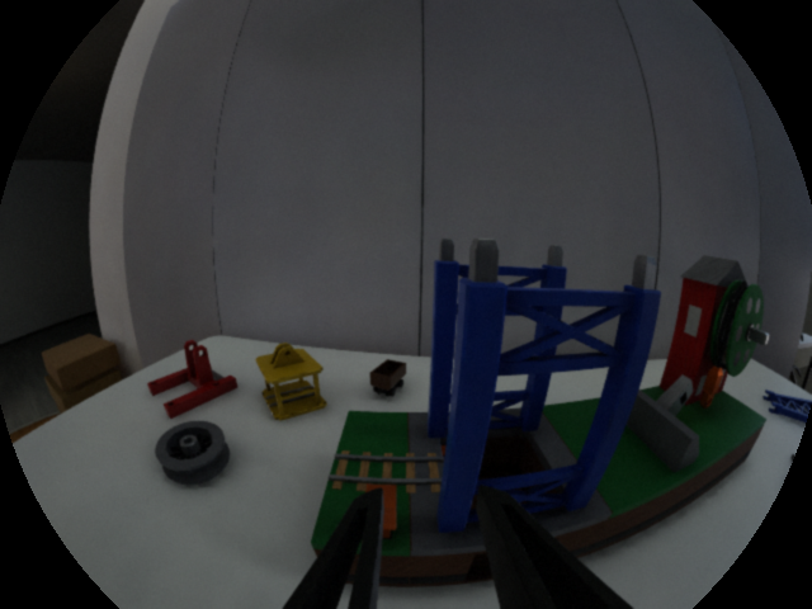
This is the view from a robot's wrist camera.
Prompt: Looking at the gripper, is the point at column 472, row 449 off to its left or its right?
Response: right

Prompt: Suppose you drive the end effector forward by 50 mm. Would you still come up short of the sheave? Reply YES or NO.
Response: YES

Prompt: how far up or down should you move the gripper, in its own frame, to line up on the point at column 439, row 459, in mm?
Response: 36 mm down

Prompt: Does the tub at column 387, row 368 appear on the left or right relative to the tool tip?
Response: left

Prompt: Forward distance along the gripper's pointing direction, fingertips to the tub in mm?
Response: around 279 mm

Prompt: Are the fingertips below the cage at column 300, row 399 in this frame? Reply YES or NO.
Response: YES

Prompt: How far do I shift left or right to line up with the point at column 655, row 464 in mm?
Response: 152 mm to the right

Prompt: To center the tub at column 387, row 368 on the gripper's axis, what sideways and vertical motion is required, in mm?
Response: 30 mm to the left / 32 mm down

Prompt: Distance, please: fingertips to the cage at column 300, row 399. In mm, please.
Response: around 262 mm

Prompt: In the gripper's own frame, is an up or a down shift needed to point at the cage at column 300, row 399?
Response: down

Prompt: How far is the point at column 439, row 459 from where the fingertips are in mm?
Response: around 89 mm

